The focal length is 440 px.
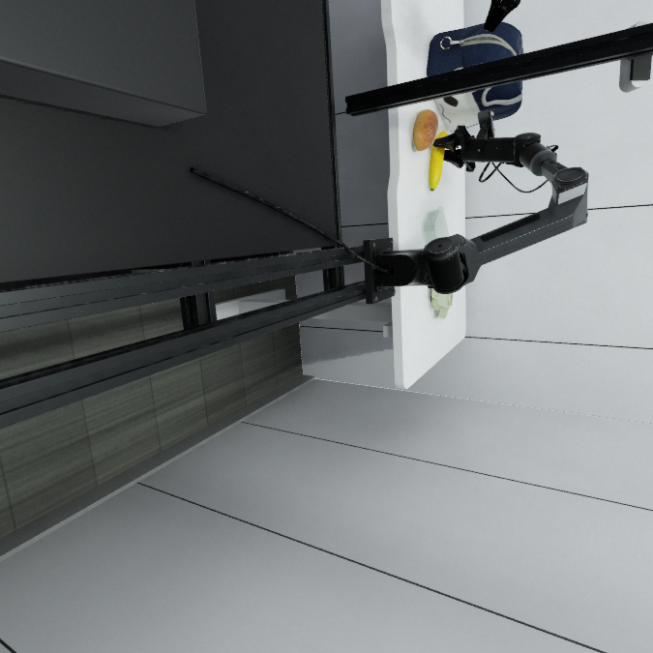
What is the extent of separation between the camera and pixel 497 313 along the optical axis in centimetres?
153.6

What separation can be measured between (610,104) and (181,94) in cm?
134.5

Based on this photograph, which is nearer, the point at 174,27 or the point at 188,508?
the point at 174,27

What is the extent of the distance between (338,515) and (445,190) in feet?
3.09

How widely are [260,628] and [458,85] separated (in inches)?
37.80

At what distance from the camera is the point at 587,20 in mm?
1233

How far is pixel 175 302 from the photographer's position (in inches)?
55.20

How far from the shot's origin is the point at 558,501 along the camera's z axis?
102.8 cm

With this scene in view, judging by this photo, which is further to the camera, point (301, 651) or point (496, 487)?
point (496, 487)

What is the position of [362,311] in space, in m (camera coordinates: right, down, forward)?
(0.110, -0.048, 1.345)

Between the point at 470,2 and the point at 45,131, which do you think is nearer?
the point at 45,131

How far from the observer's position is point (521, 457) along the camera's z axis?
1.23 m

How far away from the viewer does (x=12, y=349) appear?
3.341ft

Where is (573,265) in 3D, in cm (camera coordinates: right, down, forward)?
(78.5, -19.5, 138.4)

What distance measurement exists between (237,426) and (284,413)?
0.593ft

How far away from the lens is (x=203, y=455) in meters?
1.37

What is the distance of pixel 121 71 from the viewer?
354mm

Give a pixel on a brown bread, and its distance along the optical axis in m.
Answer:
[427, 137], 1.017 m
